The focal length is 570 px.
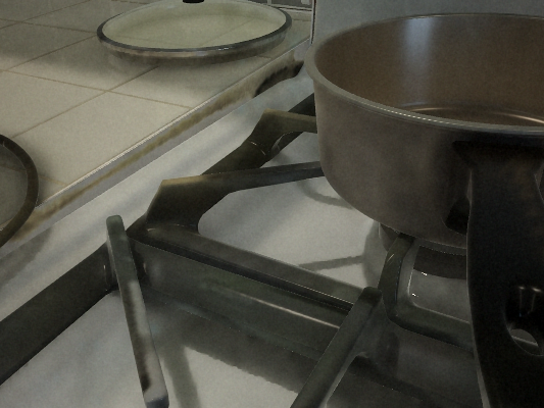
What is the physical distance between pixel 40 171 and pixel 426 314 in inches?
8.48

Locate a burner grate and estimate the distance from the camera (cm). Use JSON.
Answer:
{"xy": [417, 367], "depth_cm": 20.1}

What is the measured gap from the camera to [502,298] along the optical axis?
0.12 metres

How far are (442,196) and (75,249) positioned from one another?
17.4cm

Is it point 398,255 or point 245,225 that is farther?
point 245,225

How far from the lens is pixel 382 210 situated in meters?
0.22

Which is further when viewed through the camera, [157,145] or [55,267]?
[157,145]

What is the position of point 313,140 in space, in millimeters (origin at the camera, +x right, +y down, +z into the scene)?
(29, -44, 393)

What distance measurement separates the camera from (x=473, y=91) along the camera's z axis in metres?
0.32

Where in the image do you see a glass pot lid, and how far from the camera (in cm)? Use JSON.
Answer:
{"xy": [169, 32], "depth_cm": 45.1}

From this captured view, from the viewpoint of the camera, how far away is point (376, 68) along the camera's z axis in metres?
0.31

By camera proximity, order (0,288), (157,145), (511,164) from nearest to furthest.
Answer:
(511,164) < (0,288) < (157,145)

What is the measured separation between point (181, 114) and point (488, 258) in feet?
0.90

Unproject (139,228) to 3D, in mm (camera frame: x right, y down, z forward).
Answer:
(-64, 12, 275)

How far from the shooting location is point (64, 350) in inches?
8.89

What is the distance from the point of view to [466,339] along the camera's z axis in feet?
0.68

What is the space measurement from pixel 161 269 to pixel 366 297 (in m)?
0.10

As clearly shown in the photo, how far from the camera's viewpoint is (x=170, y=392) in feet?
0.78

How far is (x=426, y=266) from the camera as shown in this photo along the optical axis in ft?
0.93
